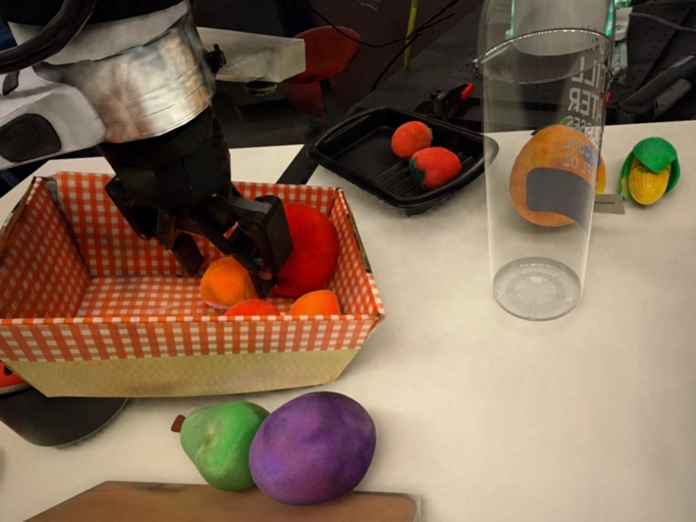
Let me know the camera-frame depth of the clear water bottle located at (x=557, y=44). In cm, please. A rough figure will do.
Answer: 23 cm
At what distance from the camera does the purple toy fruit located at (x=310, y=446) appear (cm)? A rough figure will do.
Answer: 28 cm
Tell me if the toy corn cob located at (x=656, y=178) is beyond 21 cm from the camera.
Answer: yes
